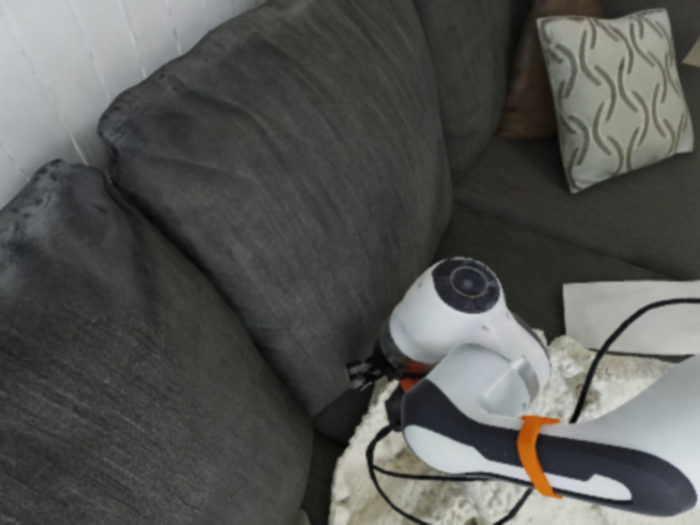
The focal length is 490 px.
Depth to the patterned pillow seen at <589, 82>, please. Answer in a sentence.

From the viewpoint of this photo, the patterned pillow seen at <589, 82> is 105.3 cm away.

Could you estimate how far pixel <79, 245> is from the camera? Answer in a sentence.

Pixel <79, 245> has a depth from the camera of 43.8 cm.

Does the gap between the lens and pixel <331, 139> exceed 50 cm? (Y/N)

Y.

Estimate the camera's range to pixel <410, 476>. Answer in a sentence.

Pixel <410, 476> is at a depth of 52.8 cm.

